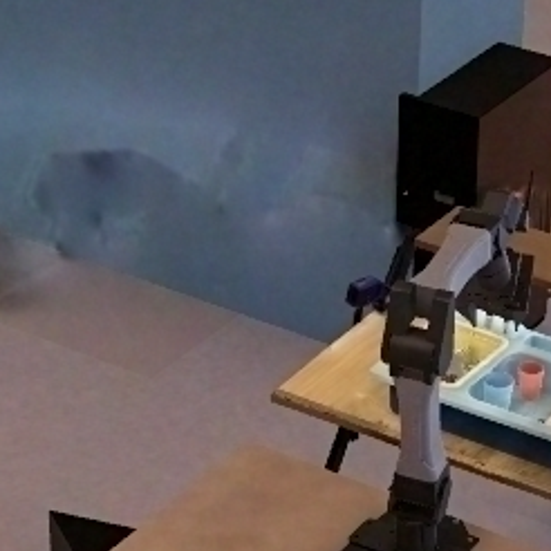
Input: How far does the camera sit from point x=415, y=305?
Output: Around 3.8 metres.
Input: How far does the camera sit from point x=314, y=520?
Output: Around 4.1 metres.
Input: How far does the camera sit from point x=348, y=487?
Output: Around 4.2 metres.
Input: How far does the camera sit from point x=390, y=511?
Output: Around 4.0 metres.
